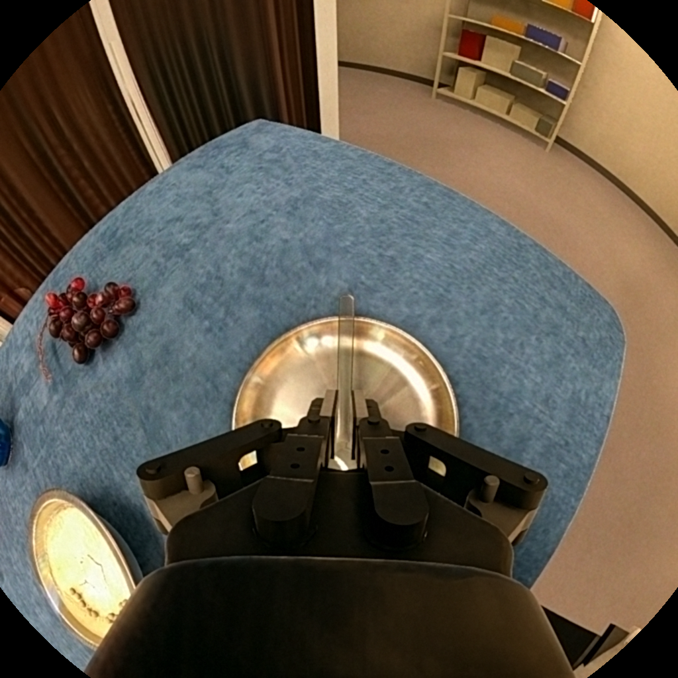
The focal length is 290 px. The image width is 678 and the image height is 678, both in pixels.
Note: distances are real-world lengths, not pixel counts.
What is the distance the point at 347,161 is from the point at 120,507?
0.406 m

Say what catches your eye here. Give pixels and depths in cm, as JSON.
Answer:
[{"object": "metal bowl", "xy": [60, 498], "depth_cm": 11.3}, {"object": "dark red grapes", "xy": [82, 331], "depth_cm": 18.4}]

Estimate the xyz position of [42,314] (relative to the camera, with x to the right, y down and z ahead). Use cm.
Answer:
(-36.7, -3.1, 22.3)

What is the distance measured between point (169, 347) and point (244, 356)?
0.222 feet

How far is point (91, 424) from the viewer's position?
17.4 cm

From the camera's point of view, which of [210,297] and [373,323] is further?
[210,297]

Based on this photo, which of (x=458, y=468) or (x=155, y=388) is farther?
(x=155, y=388)

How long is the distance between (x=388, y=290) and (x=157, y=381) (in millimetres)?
192

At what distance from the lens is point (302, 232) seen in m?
0.246

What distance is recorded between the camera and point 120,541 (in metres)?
0.120

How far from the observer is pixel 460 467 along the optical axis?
0.082m

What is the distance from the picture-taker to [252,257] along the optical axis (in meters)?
0.236

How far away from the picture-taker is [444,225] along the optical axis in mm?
250

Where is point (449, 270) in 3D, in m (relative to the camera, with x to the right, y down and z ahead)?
(0.093, -0.058, 0.227)

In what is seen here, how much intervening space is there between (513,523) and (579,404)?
188 mm

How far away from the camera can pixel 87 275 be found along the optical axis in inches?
9.49

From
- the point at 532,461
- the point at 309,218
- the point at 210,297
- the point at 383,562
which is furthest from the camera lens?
the point at 309,218

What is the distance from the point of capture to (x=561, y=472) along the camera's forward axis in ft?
0.507
